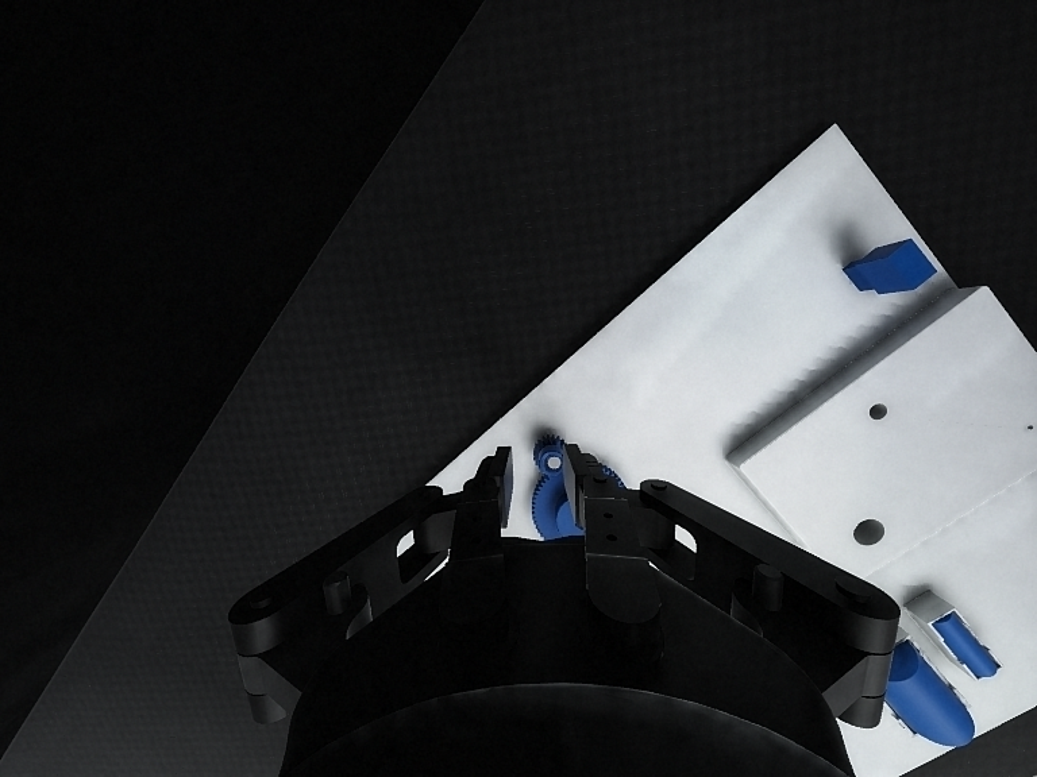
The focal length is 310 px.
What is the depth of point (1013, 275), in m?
0.174
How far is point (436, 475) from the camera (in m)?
0.207
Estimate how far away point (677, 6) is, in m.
0.161
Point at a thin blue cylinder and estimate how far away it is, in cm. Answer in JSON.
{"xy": [980, 665], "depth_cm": 18.9}
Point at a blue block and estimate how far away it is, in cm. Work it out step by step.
Location: (908, 273)
Endpoints: (876, 247), (902, 291)
Size in pixels = sqrt((902 - 876)^2 + (291 - 247)^2) = 51 px
Actual size ≈ 2.5 cm
Depth = focal length * actual size / size in pixels = 310 * 2.5 / 51 = 15.2 cm
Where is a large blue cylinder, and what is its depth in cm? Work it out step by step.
Location: (943, 727)
Endpoints: (902, 720), (945, 683)
Size in pixels = sqrt((945 - 902)^2 + (720 - 683)^2) = 57 px
Actual size ≈ 3.5 cm
Depth = focal length * actual size / size in pixels = 310 * 3.5 / 57 = 19.0 cm
